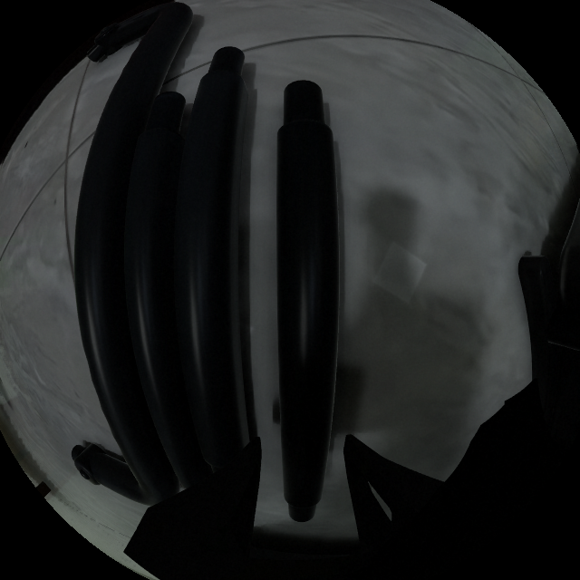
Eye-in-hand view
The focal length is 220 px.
> Tell me the distance from the viewpoint to the black support pole at column 297, row 373. Answer in a sentence.
The depth is 9.0 cm.
> Tell me the distance between the camera and the spot at column 169, row 336. Answer in a sentence.
I'd say 9.7 cm.
> Please give distance of the spot at column 169, row 336 from the black support pole at column 297, row 373. Tell me briefly.
Around 6.4 cm.
